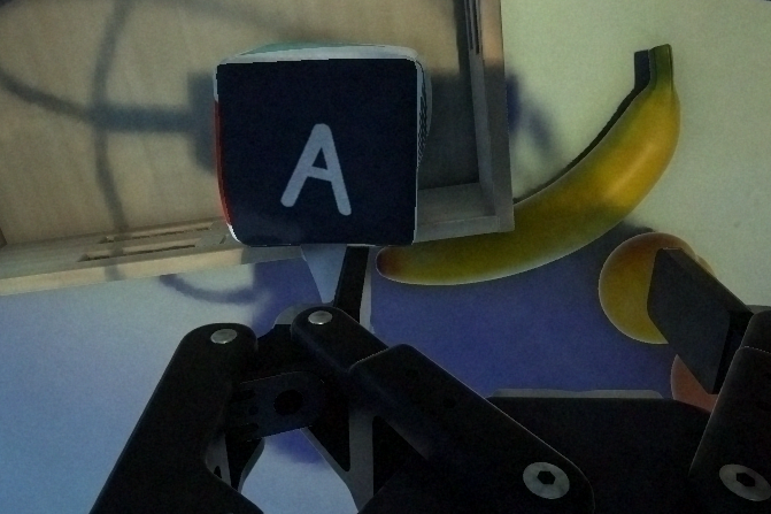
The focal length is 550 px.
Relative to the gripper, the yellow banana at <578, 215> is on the right.
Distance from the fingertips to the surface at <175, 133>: 20 centimeters.
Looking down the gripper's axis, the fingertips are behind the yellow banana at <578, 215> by 10 centimeters.
